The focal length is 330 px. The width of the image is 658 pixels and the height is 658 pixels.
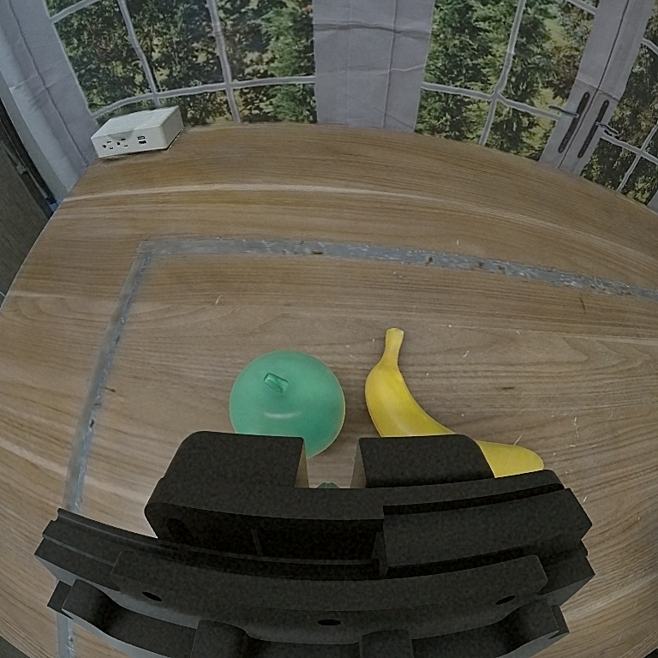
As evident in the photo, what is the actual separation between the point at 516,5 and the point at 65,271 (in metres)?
0.66

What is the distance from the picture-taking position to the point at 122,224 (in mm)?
336

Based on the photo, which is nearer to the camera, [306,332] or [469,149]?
[306,332]

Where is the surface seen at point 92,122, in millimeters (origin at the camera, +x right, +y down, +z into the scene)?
(-410, -357, 395)

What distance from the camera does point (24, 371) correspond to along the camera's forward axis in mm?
243

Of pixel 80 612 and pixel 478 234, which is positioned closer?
pixel 80 612

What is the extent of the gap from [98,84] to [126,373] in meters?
0.49

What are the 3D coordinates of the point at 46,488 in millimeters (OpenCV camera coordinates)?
(-249, 141, 194)

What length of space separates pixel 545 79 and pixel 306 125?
0.38 meters

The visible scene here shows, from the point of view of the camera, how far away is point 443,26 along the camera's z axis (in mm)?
285

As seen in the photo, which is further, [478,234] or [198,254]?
[478,234]

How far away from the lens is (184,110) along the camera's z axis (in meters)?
0.42

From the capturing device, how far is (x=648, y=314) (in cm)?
30.9

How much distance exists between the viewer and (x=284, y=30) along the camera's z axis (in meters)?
0.31

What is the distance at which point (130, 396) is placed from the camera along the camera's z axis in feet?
0.80

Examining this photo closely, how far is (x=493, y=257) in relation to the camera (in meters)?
0.33

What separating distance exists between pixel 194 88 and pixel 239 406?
0.48m
